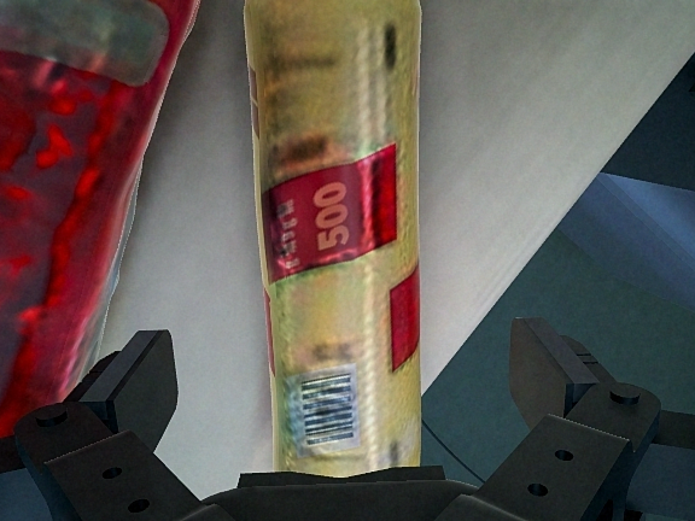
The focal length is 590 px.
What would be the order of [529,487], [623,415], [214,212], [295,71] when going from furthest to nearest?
[214,212], [295,71], [623,415], [529,487]

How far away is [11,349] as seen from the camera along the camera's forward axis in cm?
16.7

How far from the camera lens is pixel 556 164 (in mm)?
261

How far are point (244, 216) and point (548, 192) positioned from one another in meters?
0.136

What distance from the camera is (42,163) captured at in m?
0.154

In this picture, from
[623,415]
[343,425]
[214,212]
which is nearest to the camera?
[623,415]

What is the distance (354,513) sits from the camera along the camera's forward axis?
0.079 meters

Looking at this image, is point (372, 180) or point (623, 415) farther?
point (372, 180)

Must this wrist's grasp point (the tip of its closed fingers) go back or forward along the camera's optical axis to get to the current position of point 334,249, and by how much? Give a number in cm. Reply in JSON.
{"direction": "forward", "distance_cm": 3.4}

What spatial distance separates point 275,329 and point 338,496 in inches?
5.05

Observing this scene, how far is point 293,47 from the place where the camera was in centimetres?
17.4

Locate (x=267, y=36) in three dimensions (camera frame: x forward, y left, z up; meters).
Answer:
(0.178, 0.024, 0.067)

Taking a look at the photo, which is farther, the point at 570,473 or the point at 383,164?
the point at 383,164

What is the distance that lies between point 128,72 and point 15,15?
0.027 meters

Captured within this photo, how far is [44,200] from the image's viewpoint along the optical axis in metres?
0.157

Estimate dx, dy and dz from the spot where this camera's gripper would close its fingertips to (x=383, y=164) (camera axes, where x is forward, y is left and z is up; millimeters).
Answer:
(30, -12, 54)

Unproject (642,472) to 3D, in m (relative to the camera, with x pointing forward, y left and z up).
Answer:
(0.100, -0.051, -0.037)

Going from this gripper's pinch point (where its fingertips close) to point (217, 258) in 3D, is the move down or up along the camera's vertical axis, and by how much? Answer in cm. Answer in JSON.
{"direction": "up", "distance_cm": 2.4}

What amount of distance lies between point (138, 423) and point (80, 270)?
2.50 inches

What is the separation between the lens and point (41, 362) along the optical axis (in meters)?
0.172

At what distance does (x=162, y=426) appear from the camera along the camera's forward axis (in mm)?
139

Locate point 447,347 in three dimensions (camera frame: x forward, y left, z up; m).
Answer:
(0.273, -0.047, -0.041)

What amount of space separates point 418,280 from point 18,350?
128 millimetres

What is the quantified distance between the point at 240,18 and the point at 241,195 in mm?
65

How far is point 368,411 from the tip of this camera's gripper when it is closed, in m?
0.061

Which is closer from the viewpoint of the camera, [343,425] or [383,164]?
[383,164]

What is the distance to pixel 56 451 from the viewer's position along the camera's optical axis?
94 millimetres
